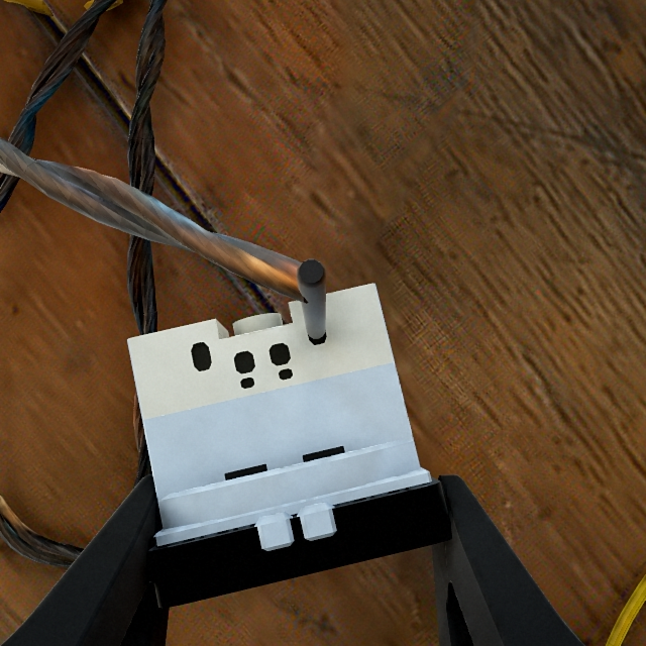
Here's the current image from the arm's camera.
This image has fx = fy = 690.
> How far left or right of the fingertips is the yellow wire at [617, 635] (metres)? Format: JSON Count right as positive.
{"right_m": 0.072}
